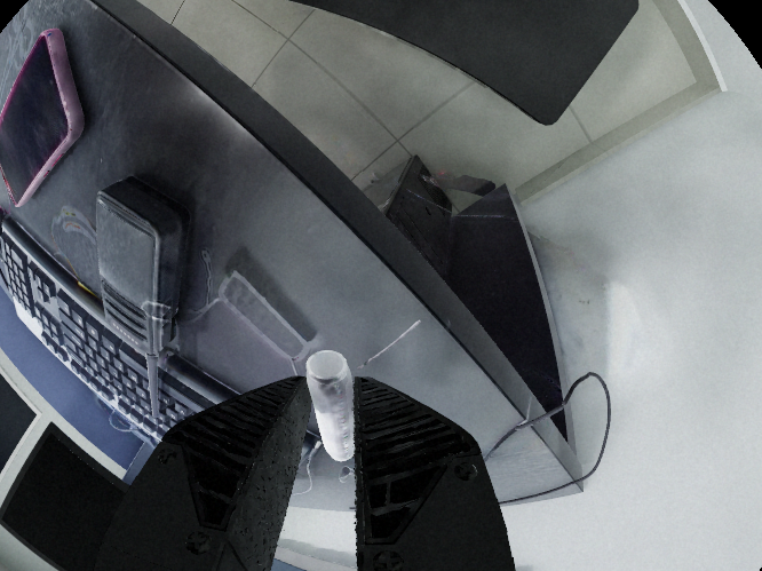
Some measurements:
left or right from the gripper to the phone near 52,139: left
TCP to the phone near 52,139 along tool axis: 4 cm
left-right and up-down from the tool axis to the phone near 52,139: 18 cm to the left and 13 cm up
